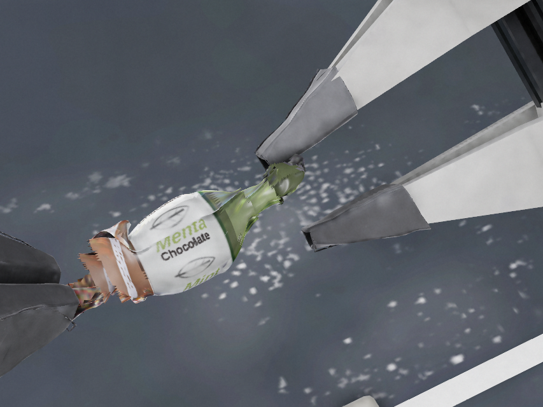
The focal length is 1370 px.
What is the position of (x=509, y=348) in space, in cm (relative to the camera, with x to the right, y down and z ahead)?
(7.6, 4.6, 43.7)

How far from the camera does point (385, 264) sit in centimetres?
46.0

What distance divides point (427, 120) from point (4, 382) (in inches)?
6.94

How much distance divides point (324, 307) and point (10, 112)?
14.8cm

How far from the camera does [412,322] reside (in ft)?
1.46

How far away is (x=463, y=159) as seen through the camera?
0.31 m

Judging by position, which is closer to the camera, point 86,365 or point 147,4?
point 86,365

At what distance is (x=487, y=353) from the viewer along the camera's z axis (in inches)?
17.20

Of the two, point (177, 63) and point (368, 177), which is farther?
point (177, 63)

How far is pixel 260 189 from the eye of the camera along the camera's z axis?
307 millimetres

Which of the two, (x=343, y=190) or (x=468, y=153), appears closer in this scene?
(x=468, y=153)

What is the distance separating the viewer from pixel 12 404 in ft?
1.44

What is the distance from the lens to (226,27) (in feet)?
1.74

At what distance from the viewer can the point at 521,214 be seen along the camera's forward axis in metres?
0.47

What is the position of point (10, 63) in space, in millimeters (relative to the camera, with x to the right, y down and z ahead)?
(-101, -54, 529)

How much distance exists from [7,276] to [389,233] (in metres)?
0.09
